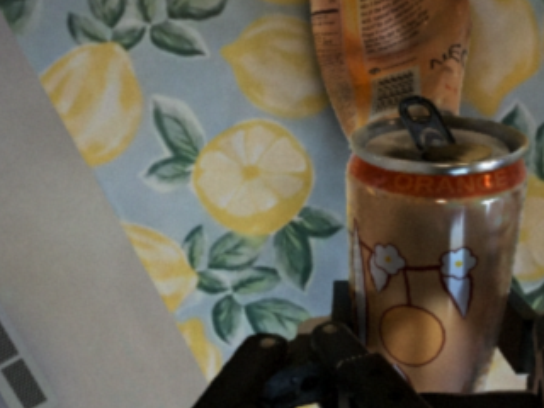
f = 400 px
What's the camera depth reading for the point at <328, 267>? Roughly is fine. 27 cm
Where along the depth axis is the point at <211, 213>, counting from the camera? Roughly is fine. 28 cm
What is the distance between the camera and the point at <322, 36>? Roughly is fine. 25 cm
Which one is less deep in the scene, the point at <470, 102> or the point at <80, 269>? the point at <470, 102>
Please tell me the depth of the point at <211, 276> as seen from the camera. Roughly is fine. 29 cm
